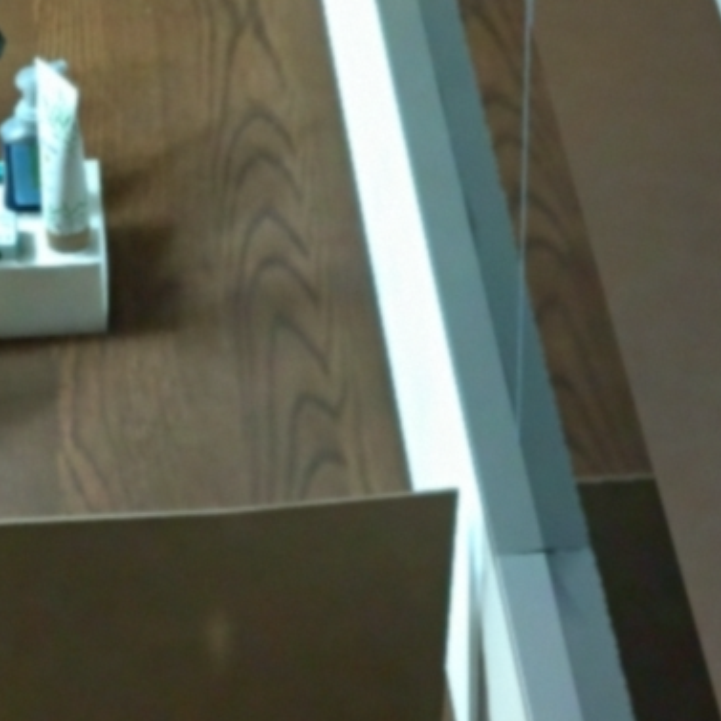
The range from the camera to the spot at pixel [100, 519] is 274 cm.
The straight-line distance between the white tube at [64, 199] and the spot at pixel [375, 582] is 75 cm.
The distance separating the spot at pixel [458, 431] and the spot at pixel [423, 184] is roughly 29 cm.
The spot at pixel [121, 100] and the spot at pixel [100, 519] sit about 120 cm from each other.
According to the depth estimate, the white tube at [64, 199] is 342 cm from the camera.
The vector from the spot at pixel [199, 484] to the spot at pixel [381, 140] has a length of 40 cm.
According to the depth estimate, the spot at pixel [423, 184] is 305 cm from the camera.
